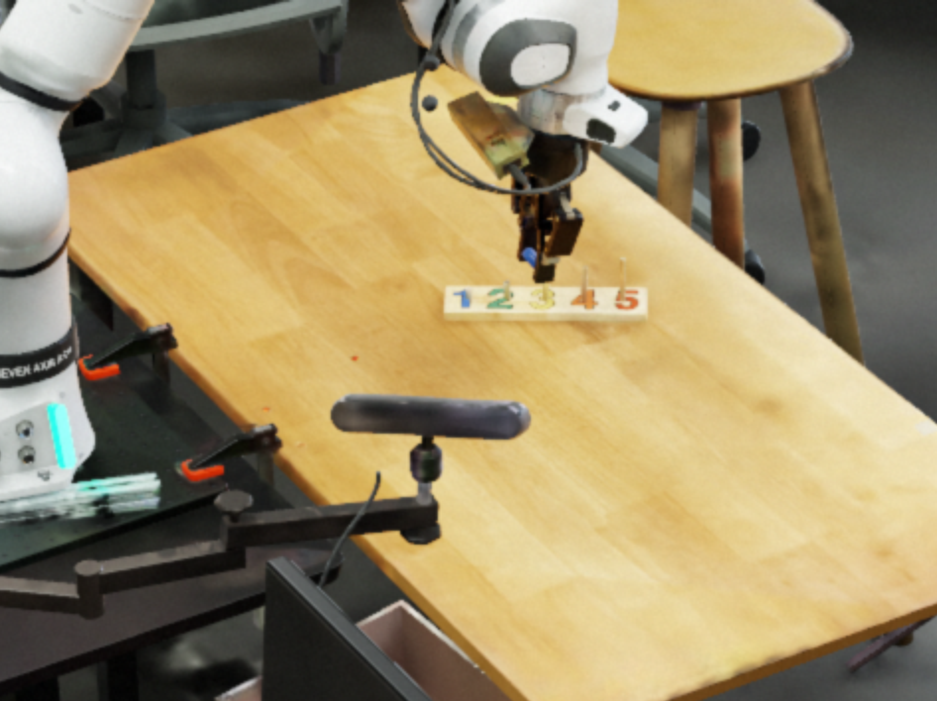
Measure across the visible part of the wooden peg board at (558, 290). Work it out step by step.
True span ≈ 21.5 cm
Endpoints: (445, 290), (647, 290)
Apparent span = 647 − 445 = 202 px
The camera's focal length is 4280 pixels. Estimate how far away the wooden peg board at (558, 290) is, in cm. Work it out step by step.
Distance = focal length × true span / apparent span = 4280 × 21.5 / 202 = 455.5 cm
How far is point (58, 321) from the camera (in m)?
4.176
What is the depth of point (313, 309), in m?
4.584
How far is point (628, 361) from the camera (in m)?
4.480
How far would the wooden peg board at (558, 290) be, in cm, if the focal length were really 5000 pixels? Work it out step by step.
Distance = focal length × true span / apparent span = 5000 × 21.5 / 202 = 532.2 cm
